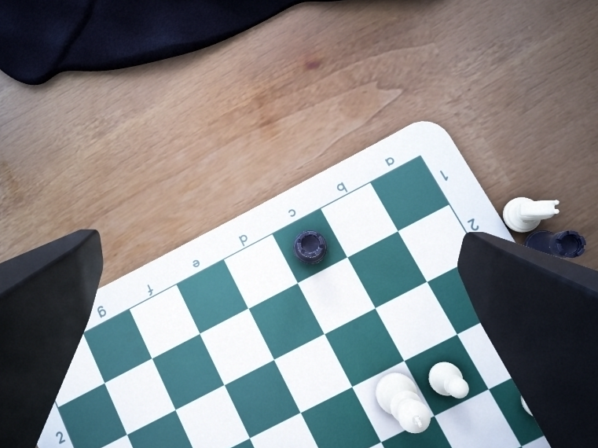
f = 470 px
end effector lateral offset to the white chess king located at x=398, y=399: right by 8.0 cm
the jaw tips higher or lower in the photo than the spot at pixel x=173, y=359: higher
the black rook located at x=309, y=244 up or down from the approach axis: down
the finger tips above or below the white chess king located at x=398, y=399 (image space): above
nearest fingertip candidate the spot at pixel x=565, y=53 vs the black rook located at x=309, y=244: the black rook located at x=309, y=244
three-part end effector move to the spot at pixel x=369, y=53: right by 8.4 cm, up by 2.3 cm, forward by 25.5 cm
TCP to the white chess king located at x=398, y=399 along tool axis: 10.0 cm
